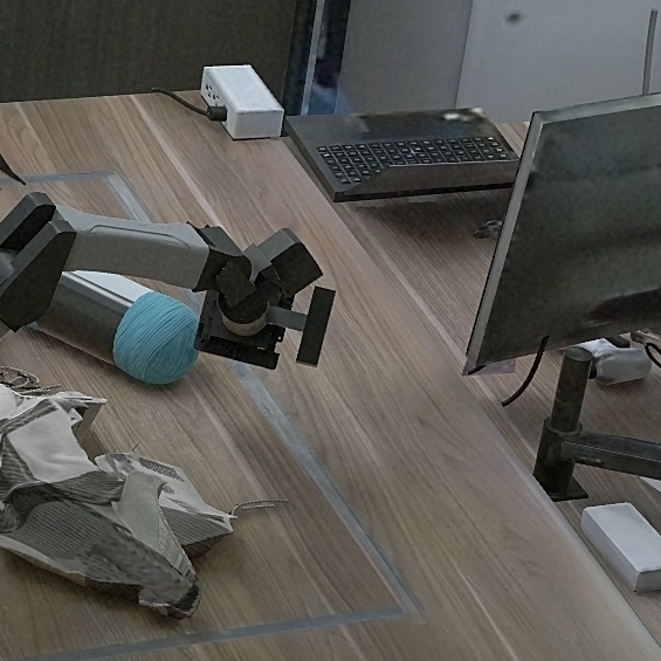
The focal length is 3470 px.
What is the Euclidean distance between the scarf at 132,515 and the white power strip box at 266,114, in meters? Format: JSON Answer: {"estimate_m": 1.09}
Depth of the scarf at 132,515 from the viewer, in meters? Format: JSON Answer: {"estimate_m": 3.86}
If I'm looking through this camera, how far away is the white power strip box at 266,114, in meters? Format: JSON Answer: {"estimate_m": 4.82}
